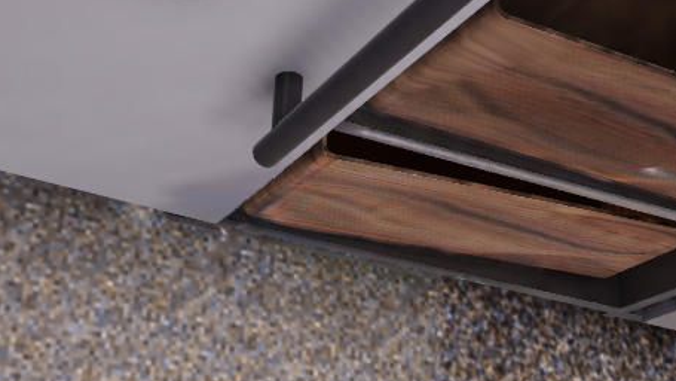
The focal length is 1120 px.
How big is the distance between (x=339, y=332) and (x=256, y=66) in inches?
11.10

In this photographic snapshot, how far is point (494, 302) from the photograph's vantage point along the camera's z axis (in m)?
0.819

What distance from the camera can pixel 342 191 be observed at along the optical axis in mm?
683

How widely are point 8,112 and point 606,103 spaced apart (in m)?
0.303

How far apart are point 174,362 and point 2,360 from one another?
106 millimetres

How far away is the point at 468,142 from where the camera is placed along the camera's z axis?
61.4cm

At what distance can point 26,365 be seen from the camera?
64.1 cm

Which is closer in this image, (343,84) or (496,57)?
(343,84)

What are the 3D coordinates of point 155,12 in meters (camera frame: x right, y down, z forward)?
(-0.078, -0.076, 0.475)

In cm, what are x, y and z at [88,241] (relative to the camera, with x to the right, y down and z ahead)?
(-15.4, 3.2, 68.5)

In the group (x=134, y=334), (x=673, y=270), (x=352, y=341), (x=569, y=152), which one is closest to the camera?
(x=569, y=152)

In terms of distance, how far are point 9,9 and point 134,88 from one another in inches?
3.18

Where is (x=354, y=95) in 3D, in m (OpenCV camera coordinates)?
(0.007, -0.039, 0.460)

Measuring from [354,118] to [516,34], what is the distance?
0.342ft

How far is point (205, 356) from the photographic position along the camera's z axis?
0.697 metres

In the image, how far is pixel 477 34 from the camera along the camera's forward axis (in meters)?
0.516

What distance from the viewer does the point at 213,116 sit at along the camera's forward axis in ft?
1.847

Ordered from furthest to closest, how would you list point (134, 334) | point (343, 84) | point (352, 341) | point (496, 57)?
point (352, 341), point (134, 334), point (496, 57), point (343, 84)

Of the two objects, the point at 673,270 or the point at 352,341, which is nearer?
the point at 352,341

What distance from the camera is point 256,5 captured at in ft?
1.535

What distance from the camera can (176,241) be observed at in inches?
28.12

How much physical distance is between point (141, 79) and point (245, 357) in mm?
243

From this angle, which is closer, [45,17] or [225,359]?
[45,17]
